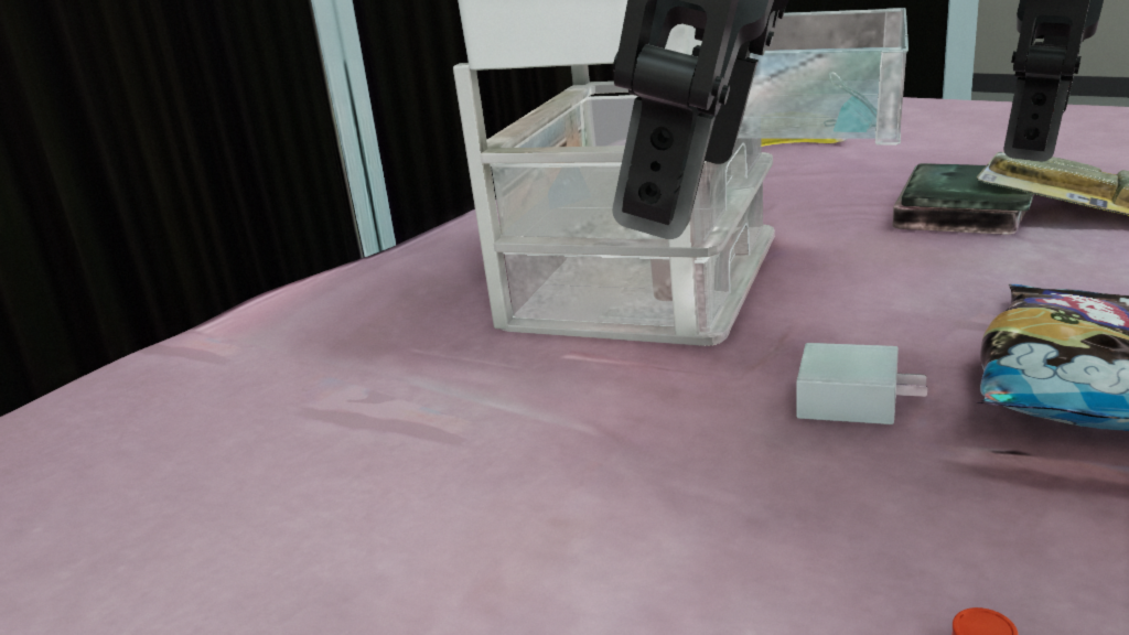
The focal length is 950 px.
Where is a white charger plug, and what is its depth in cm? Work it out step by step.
Location: (835, 380)
Edges: (797, 381), (926, 386)
Apparent size = sqrt((926 - 797)^2 + (386 - 381)^2) = 129 px
Physical size: about 7.0 cm
Distance = focal length * physical size / apparent size = 950 * 7.0 / 129 = 51.6 cm
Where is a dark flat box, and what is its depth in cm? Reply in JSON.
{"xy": [938, 198], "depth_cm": 75.7}
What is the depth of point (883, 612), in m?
0.389
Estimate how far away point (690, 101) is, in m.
0.233
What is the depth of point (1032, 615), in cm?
37.9
